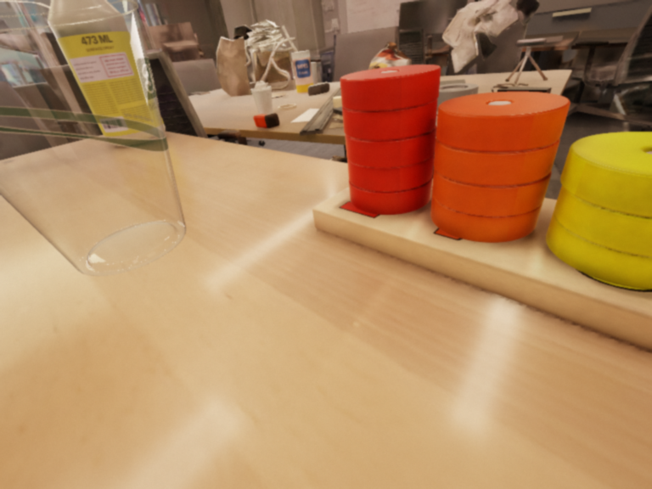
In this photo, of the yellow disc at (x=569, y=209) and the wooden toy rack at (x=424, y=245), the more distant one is the wooden toy rack.
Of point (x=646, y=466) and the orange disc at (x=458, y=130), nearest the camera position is point (x=646, y=466).
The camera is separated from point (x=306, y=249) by fourteen centimetres.
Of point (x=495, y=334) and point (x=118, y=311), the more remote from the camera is point (x=118, y=311).
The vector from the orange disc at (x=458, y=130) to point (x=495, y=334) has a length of six centimetres.
